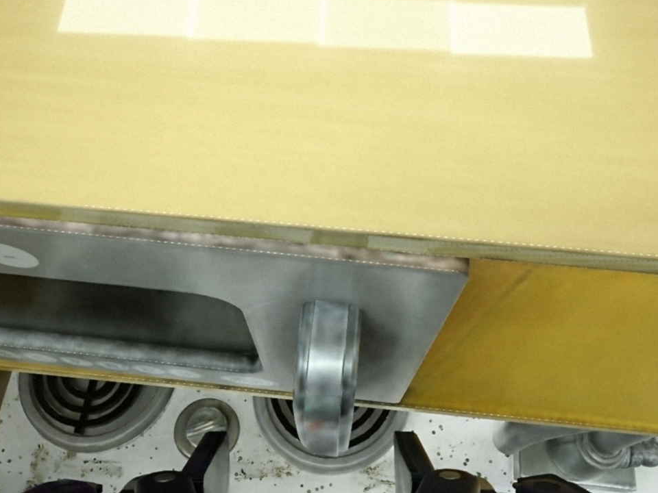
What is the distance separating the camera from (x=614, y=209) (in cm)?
13.5

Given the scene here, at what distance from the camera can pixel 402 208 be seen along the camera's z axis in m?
0.14

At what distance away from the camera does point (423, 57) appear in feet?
0.50

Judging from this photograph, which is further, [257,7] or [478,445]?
[478,445]

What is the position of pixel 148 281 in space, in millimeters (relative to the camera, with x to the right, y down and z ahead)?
(-50, 10, 173)

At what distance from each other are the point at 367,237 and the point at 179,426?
0.44 meters

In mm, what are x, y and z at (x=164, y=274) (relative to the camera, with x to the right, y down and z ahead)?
(-44, 7, 167)

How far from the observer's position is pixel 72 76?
0.15m

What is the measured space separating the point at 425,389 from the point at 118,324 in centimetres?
14.2

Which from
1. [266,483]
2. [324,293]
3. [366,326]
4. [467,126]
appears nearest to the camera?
[467,126]

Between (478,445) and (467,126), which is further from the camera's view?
(478,445)

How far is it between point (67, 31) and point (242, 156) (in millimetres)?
59

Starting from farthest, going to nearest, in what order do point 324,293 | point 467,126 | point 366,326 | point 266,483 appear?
point 266,483, point 366,326, point 324,293, point 467,126

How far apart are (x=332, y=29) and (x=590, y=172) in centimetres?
7.1

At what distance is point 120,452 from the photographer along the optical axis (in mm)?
516

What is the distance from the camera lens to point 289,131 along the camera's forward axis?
0.14m

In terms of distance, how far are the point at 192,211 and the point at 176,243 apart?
1.6cm

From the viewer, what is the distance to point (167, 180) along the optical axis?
0.14m

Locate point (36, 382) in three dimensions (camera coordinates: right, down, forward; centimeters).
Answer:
(-24.5, 11.4, 52.3)

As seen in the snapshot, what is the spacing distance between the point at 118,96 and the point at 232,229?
4.4 centimetres

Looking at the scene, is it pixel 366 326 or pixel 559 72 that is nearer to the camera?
pixel 559 72

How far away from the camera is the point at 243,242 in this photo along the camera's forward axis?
5.84 inches

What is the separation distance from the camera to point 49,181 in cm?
13.9
